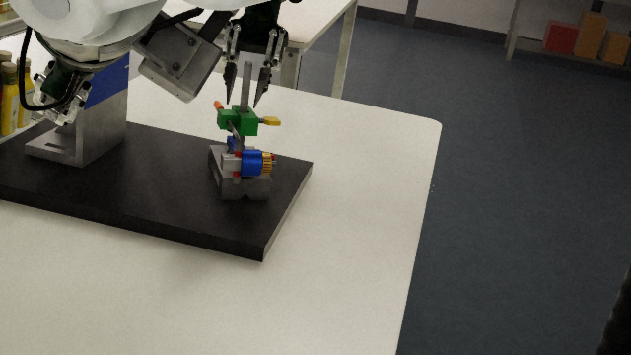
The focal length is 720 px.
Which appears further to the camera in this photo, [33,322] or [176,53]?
[33,322]

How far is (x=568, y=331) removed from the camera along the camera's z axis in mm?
2134

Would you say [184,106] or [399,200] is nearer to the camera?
[399,200]

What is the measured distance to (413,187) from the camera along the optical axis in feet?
3.633

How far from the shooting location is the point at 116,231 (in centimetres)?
85.5

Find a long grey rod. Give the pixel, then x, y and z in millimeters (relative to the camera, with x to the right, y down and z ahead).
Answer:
[247,76], at (-79, -118, 846)

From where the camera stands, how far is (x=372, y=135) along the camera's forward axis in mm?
1294

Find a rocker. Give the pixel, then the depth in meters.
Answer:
(254,161), 0.880 meters

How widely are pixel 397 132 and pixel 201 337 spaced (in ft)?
2.377

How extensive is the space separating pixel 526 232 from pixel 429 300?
0.723m

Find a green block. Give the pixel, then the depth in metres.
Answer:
(247, 127), 0.849 metres

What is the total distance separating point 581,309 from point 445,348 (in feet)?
1.865

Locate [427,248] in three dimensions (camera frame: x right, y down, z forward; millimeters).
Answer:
(384, 242, 2480)

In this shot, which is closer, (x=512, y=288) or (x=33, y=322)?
(x=33, y=322)

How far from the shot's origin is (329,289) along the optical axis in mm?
810

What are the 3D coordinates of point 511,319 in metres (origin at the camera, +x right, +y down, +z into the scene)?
(0.582, 0.423, 2.146)

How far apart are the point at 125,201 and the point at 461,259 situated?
1740 millimetres

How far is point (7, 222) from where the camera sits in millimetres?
836

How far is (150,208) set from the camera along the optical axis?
0.871 metres

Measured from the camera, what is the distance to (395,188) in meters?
1.094
